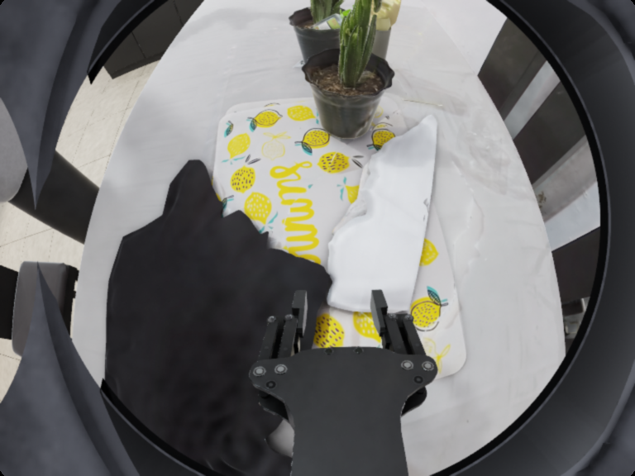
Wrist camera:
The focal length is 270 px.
Can you measure the white shirt at [395, 215] to the lemon placemat at [281, 101]?
[1] 0.53 m
[2] 0.27 m
[2] 0.27 m
Depth reading at the lemon placemat at [281, 101]?
[1] 0.67 m
[2] 0.42 m
[2] 0.42 m
What is the depth value of the black pot at [350, 59]?
[1] 0.04 m
[2] 0.15 m
[3] 0.08 m
[4] 0.27 m
[4] 0.27 m
